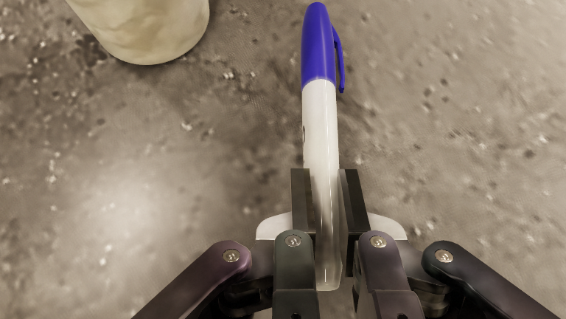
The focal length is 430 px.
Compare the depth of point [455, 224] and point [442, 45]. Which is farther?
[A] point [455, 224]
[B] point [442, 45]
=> B
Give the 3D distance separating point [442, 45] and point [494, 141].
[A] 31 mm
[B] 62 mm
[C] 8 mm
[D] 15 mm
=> B
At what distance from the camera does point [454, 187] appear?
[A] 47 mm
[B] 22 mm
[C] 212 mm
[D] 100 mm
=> C
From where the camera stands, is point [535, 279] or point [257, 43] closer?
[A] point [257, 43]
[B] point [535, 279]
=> B
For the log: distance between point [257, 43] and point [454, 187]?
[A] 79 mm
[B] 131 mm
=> B
